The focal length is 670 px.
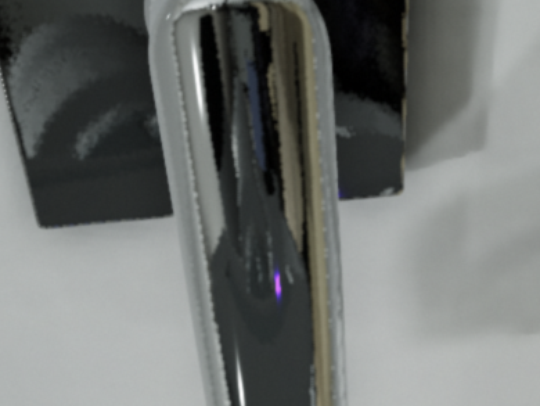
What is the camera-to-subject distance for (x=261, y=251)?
0.066 m

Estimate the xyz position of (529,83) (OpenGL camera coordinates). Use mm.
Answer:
(53, 24, -132)

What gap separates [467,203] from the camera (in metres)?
0.140

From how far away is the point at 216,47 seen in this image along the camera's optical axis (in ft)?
0.195

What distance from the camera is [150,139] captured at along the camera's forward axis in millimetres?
117

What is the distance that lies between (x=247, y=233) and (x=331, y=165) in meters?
0.011

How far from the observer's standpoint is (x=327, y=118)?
0.218ft

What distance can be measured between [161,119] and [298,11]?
1.7 cm

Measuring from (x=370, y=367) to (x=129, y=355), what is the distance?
53 mm

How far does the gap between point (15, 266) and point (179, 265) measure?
29 millimetres

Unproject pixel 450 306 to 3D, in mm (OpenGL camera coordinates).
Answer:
(42, -24, -150)

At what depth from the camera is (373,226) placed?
0.458ft

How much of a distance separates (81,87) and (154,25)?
5.3 centimetres

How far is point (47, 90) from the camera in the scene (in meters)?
0.112

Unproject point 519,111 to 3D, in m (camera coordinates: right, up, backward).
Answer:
(0.051, 0.019, -0.134)

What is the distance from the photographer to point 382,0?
11.2 cm

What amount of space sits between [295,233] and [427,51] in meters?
0.074

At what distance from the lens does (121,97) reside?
11.4 centimetres
